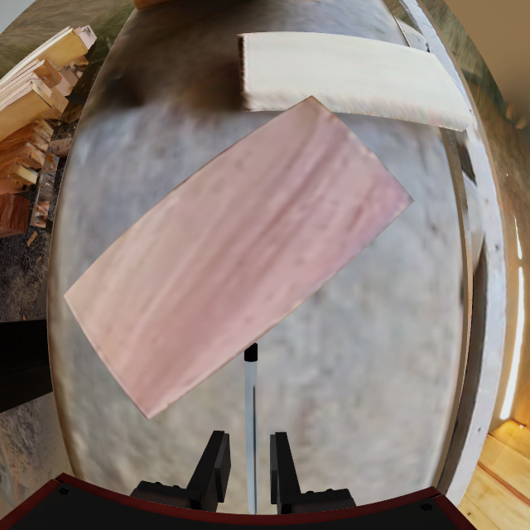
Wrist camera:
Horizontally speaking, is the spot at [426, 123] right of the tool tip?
yes
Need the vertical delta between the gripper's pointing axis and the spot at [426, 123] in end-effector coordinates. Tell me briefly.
That's 23.1 centimetres up, gripper frame.
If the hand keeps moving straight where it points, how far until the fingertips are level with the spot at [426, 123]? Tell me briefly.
1.2 centimetres.
